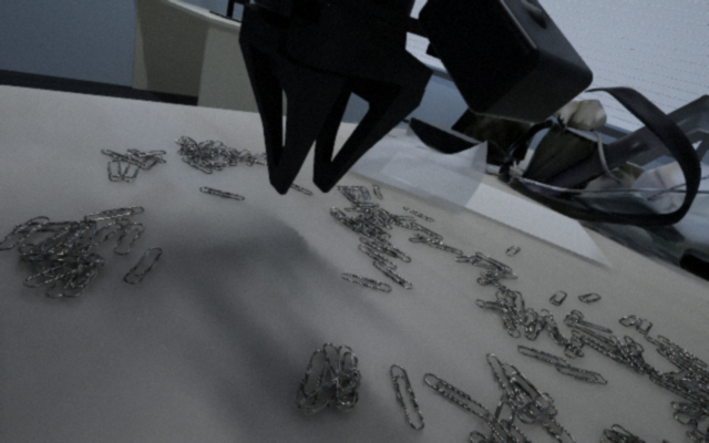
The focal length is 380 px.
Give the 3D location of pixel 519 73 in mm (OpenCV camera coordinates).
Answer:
(42, -38, 97)

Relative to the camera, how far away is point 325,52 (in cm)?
14.4

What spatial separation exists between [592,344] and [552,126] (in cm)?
44.8

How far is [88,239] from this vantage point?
0.551ft

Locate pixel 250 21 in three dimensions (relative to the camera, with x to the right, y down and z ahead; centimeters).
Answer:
(-4.8, -9.2, 17.4)

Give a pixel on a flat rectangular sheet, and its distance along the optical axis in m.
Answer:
[547, 229], 0.389 m

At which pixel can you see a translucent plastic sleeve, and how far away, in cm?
[464, 174], 43.3 cm

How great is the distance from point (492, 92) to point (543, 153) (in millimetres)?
538

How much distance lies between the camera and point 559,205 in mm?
493

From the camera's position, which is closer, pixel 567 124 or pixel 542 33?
pixel 542 33

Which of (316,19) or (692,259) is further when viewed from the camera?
(692,259)

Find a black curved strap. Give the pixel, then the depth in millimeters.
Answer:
(675, 137), 420 millimeters

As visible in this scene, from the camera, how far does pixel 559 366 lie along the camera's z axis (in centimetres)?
19.2

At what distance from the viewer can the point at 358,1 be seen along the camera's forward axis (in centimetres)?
14.2

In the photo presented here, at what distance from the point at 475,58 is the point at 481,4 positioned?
1.3cm

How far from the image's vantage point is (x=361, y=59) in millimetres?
158

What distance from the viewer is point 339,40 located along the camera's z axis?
0.478 ft

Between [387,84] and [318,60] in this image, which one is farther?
[387,84]

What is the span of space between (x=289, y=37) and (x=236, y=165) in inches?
6.52

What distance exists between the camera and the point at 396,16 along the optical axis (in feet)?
0.508
